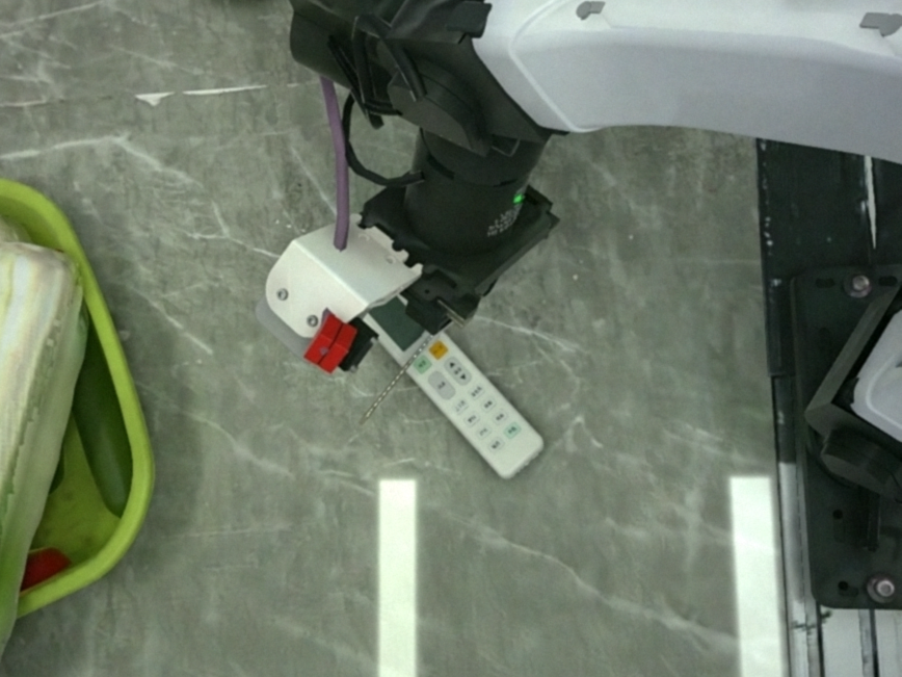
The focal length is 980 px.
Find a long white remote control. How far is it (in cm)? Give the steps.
Position in the image: (447, 391)
Opposite edges: (455, 425), (495, 388)
Apparent size = sqrt((495 - 455)^2 + (425 - 388)^2) = 54 px
Actual size ≈ 3.5 cm
Distance = focal length * actual size / apparent size = 980 * 3.5 / 54 = 63.5 cm
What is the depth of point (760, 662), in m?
0.583
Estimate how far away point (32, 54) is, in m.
0.740
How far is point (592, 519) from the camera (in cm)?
61.4
